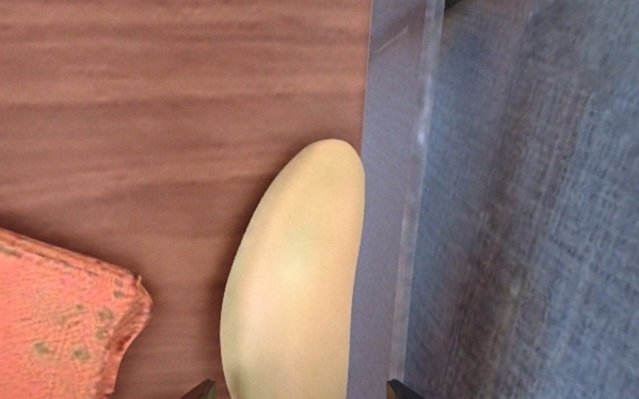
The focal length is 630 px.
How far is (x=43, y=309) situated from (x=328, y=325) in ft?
0.225

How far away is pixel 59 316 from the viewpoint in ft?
0.496

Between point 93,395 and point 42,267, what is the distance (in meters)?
0.039

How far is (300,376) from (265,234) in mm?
34

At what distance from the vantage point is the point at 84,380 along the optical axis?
0.160 meters

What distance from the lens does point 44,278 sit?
5.80 inches

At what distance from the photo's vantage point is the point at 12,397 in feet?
0.516

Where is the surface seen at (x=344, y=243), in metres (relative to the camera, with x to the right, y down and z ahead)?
(0.006, 0.010, 0.147)

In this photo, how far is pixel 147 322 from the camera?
0.539 ft

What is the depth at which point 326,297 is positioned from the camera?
14.6 cm

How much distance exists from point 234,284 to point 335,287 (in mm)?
25

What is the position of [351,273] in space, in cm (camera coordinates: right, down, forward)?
(0.8, 1.8, 15.2)

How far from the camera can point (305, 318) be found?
0.476 ft

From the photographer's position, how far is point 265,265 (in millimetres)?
146
